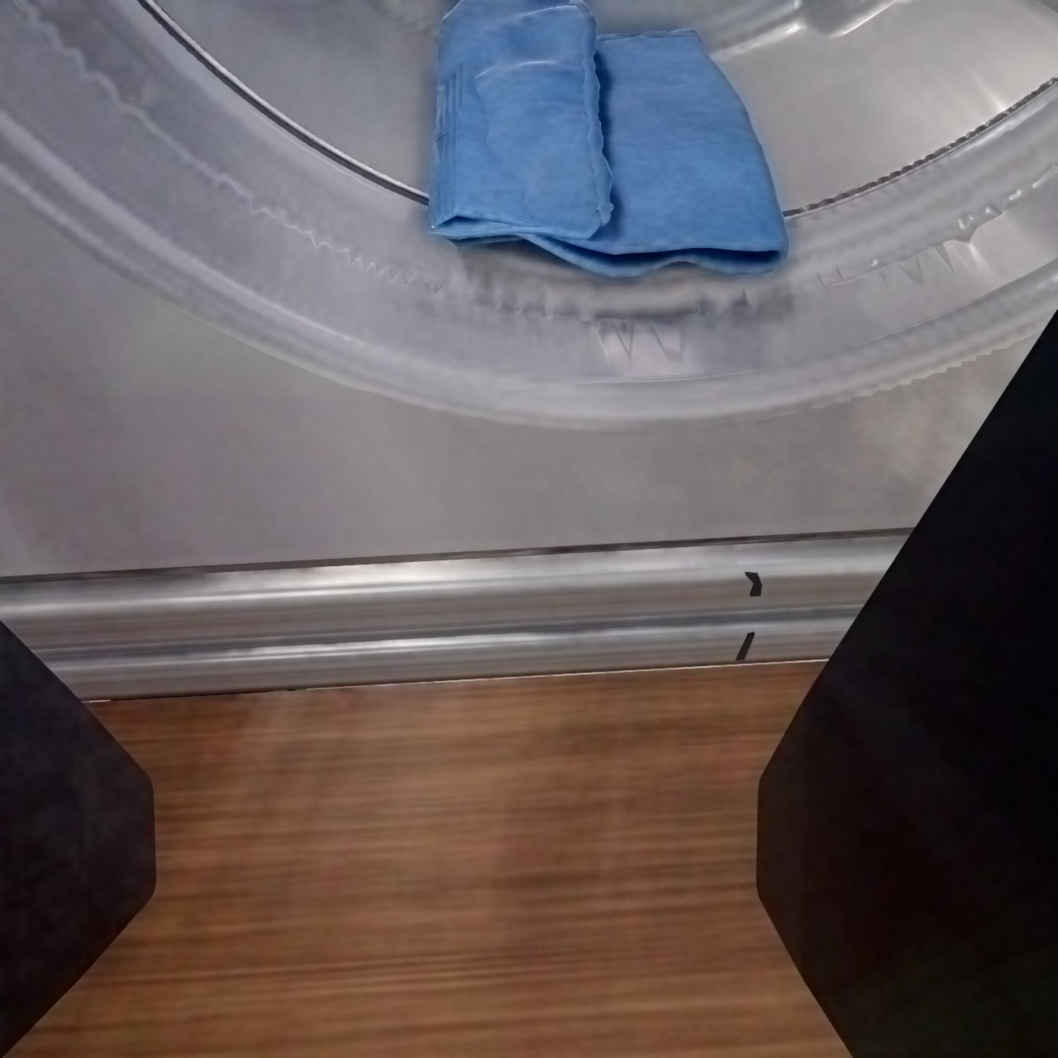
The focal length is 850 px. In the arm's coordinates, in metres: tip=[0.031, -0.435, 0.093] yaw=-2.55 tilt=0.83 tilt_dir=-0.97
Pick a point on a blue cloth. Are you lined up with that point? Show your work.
Blue cloth: pixel (549, 102)
Spot straight below the gripper: below the picture
Offset right in the picture ~ 0.011 m
Offset up in the picture ~ 0.152 m
Picture right, in the arm's axes = (cos(yaw), sin(yaw)) = (cos(-2.55), sin(-2.55)) = (-0.830, -0.558)
Picture up, in the arm's axes = (-sin(yaw), cos(yaw)) = (0.558, -0.830)
Move = offset right * picture right + offset up * picture up = 0.011 * (-0.830, -0.558) + 0.152 * (0.558, -0.830) = (0.076, -0.132) m
New position = tip + move = (0.031, -0.435) + (0.076, -0.132) = (0.107, -0.567) m
Length of the move = sqrt(0.076**2 + (-0.132)**2) = 0.152 m
Lined up (within 0.02 m)? 0.152 >= 0.02, so no
